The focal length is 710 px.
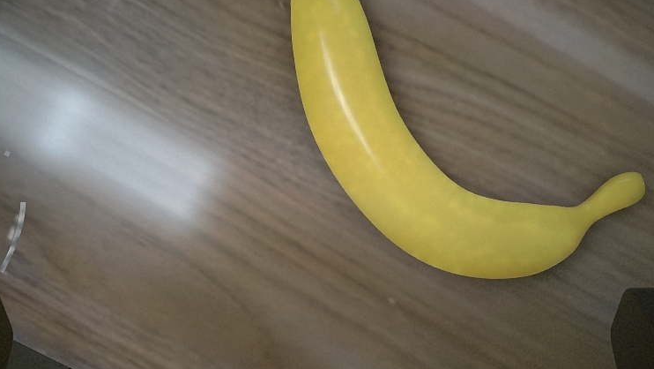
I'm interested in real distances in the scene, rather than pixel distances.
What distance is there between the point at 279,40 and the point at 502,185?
0.370 feet

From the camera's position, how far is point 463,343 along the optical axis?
0.303 m

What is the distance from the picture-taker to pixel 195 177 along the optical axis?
29.4 centimetres

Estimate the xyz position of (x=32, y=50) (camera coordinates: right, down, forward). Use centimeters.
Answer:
(-12.0, -5.4, 28.8)

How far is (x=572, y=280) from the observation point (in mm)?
307

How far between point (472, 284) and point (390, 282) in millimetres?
35

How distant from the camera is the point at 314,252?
0.298 meters

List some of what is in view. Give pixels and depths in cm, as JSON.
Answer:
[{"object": "yellow banana", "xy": [397, 206], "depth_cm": 26.7}]

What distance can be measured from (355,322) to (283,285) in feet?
0.113

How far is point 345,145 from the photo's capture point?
10.51 inches

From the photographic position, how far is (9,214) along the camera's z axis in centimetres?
28.9

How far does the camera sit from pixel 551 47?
0.999 ft

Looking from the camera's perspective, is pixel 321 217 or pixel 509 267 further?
pixel 321 217

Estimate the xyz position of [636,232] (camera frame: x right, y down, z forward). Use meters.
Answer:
(0.135, 0.021, 0.308)

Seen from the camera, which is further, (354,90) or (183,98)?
(183,98)

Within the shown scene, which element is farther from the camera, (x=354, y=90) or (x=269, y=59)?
(x=269, y=59)

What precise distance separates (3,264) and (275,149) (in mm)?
120

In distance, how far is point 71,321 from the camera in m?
0.291
